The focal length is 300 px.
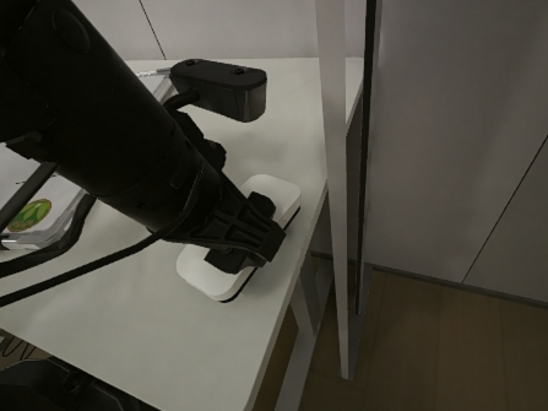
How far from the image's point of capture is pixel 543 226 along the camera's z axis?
69.9cm

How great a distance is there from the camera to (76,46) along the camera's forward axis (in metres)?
0.102

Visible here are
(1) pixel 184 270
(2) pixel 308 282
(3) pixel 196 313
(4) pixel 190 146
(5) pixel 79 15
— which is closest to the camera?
(5) pixel 79 15

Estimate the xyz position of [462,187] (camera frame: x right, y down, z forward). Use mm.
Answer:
(444, -44, 697)

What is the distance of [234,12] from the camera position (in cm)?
57.7

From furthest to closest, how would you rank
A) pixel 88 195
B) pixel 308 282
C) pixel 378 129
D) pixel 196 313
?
1. pixel 308 282
2. pixel 378 129
3. pixel 196 313
4. pixel 88 195

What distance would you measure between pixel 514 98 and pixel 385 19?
10.58 inches

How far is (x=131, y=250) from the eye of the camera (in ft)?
0.393

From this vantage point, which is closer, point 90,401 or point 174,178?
point 174,178

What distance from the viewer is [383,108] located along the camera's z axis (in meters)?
0.619

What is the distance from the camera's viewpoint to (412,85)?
56.1 centimetres

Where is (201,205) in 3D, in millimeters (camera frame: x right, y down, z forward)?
(-42, 0, 176)

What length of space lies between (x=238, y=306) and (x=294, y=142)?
0.237 metres

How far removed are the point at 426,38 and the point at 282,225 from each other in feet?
1.479

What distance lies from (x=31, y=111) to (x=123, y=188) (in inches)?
1.99

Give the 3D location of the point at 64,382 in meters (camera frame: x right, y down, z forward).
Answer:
(-0.536, 0.450, 0.794)

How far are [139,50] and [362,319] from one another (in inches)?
39.23

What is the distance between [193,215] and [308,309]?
27.38 inches

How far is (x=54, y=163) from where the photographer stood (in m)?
0.120

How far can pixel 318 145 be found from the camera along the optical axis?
1.332 feet

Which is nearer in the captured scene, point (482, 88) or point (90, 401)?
point (482, 88)

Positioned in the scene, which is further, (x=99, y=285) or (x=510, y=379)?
(x=510, y=379)

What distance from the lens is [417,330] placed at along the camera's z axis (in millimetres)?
941
